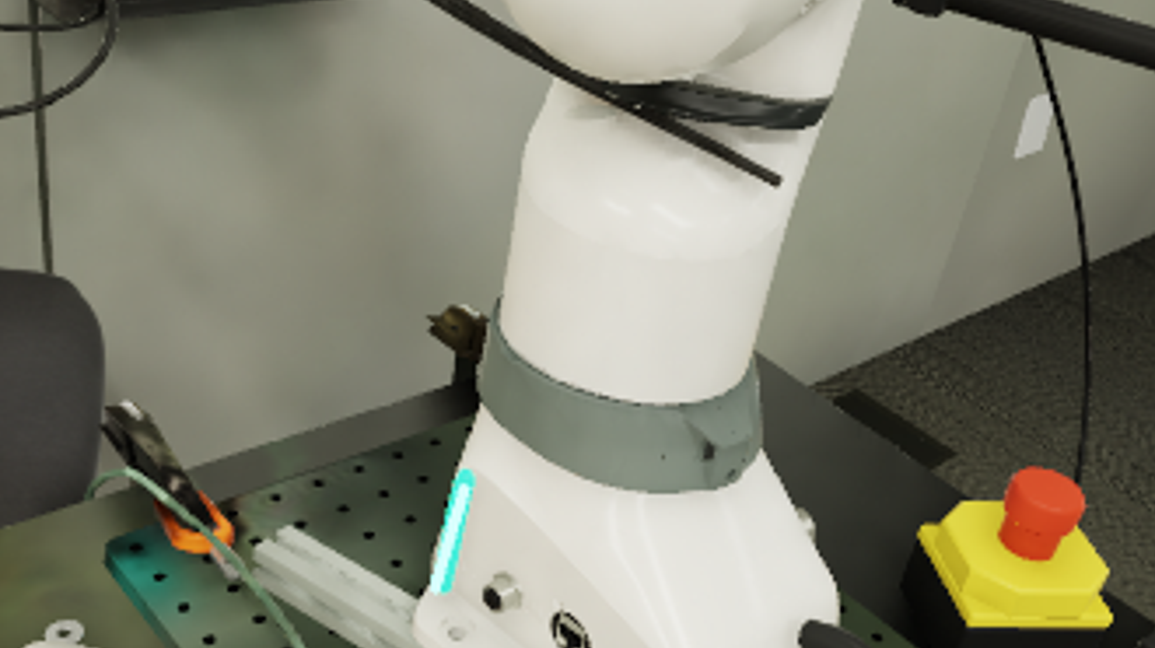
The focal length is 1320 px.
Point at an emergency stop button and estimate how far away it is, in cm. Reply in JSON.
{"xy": [1013, 621], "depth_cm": 65.8}
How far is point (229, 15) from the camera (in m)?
1.273
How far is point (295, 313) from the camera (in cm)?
152.4
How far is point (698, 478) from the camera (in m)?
0.541
